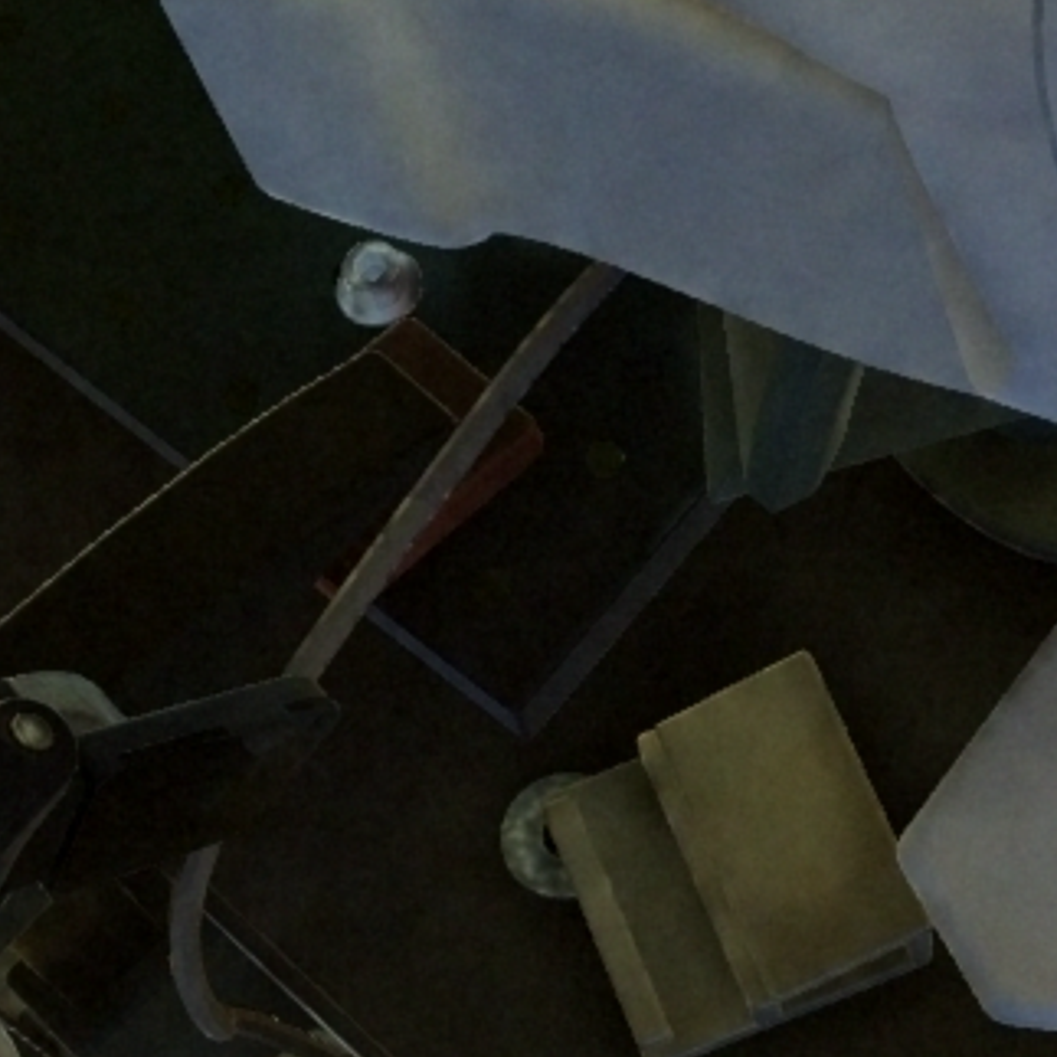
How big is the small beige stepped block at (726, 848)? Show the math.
Actual size ≈ 4.5 cm
Endpoints: (670, 717), (798, 1015)
Size in pixels = √((798 - 670)² + (1015 - 717)²) = 324 px
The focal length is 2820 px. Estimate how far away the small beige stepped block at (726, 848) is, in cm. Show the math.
Depth = focal length · actual size / size in pixels = 2820 · 4.5 / 324 = 39.2 cm
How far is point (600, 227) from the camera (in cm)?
24.1
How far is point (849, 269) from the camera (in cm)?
22.0
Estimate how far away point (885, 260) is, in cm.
21.6
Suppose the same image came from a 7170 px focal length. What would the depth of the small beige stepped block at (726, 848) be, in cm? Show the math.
Depth = focal length · actual size / size in pixels = 7170 · 4.5 / 324 = 99.6 cm
